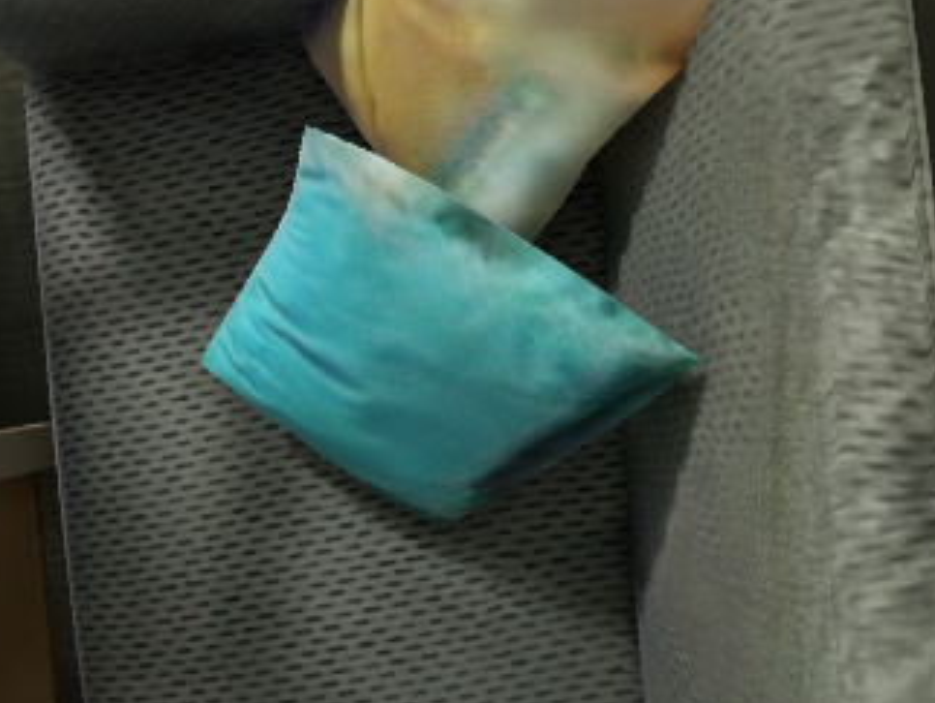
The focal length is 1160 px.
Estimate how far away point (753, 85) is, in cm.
69.6
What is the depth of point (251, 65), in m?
1.048
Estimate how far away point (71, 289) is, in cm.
103.8
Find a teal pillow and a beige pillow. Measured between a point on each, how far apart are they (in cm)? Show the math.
Teal pillow: pixel (500, 341), depth ≈ 78.1 cm
Beige pillow: pixel (451, 10), depth ≈ 80.0 cm
Gap across the image ≈ 22.9 cm
Depth gap = 80.0 - 78.1 = 1.9 cm
Distance = sqrt(gap across the image^2 + depth gap^2) = sqrt(22.9^2 + 1.9^2) = 23.0 cm
